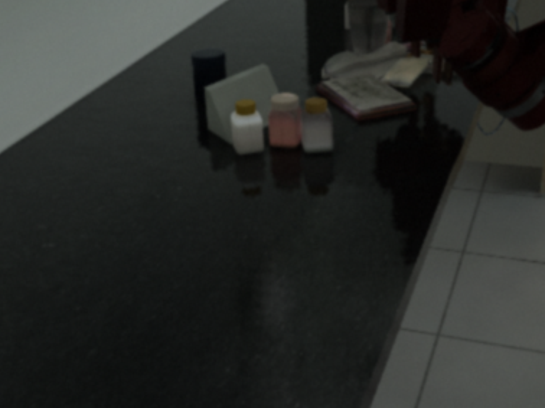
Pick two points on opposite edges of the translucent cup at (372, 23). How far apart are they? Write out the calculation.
Actual size ≈ 6.2 cm
Endpoints: (350, 27), (387, 21)
Size in the image = √((387 − 350)² + (27 − 21)²) = 37 px
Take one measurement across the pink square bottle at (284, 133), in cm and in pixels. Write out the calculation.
Actual size ≈ 4.9 cm
Endpoints: (284, 111), (284, 146)
Size in the image = 146 − 111 = 35 px
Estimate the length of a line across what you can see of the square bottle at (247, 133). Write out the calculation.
Actual size ≈ 5.3 cm
Endpoints: (246, 115), (249, 154)
Size in the image = √((249 − 246)² + (154 − 115)²) = 39 px
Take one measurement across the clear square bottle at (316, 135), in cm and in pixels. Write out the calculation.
Actual size ≈ 5.2 cm
Endpoints: (316, 114), (316, 152)
Size in the image = 152 − 114 = 38 px
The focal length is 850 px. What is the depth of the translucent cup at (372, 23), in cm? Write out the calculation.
Depth = focal length × actual size / size in the image = 850 × 6.2 / 37 = 142.4 cm
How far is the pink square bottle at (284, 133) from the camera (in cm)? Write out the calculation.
Depth = focal length × actual size / size in the image = 850 × 4.9 / 35 = 119.0 cm
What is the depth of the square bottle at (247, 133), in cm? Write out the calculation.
Depth = focal length × actual size / size in the image = 850 × 5.3 / 39 = 115.5 cm
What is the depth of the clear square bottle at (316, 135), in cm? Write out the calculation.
Depth = focal length × actual size / size in the image = 850 × 5.2 / 38 = 116.3 cm
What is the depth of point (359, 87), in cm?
130.6
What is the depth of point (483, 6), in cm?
89.4
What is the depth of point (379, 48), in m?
1.45
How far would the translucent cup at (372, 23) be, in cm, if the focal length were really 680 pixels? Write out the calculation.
Depth = focal length × actual size / size in the image = 680 × 6.2 / 37 = 113.9 cm
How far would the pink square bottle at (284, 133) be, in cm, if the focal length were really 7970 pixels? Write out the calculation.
Depth = focal length × actual size / size in the image = 7970 × 4.9 / 35 = 1115.8 cm
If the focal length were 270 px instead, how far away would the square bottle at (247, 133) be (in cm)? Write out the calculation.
Depth = focal length × actual size / size in the image = 270 × 5.3 / 39 = 36.7 cm
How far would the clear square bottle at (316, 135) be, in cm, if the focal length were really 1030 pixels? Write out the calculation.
Depth = focal length × actual size / size in the image = 1030 × 5.2 / 38 = 140.9 cm
